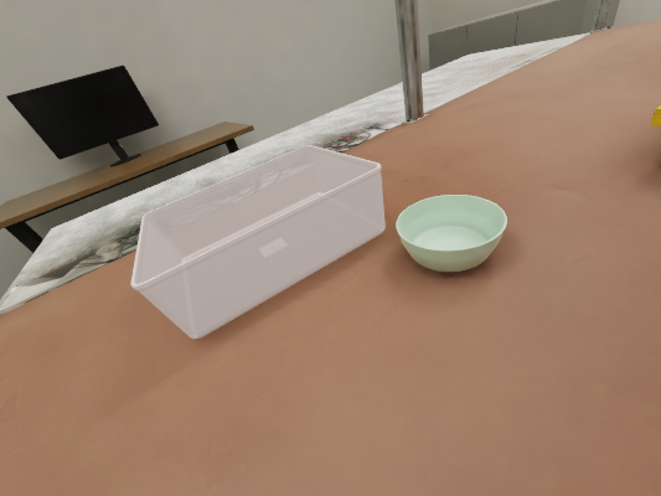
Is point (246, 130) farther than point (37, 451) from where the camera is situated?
Yes

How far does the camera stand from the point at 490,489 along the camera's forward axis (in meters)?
0.171

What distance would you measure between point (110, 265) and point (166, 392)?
0.430 m

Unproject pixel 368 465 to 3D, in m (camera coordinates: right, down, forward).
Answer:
(0.028, 0.156, 0.196)

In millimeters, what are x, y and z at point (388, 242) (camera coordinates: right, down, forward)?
(87, -9, 398)

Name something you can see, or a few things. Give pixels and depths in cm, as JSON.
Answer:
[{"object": "translucent plastic box", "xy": [186, 264], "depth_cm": 28.3}, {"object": "mint green bowl", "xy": [463, 221], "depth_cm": 36.7}]

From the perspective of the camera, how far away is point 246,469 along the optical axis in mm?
215

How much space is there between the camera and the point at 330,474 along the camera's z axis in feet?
0.650

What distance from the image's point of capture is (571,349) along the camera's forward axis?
0.727ft

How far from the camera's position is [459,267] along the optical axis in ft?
0.990

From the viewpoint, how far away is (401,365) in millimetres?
248

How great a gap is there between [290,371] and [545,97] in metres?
0.921

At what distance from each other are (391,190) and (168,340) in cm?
43.7

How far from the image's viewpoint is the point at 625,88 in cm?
62.4

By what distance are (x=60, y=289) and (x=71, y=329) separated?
19.2 centimetres

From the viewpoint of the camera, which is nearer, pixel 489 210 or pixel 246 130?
pixel 489 210

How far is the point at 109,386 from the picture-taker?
1.047ft

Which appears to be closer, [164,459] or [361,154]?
[164,459]
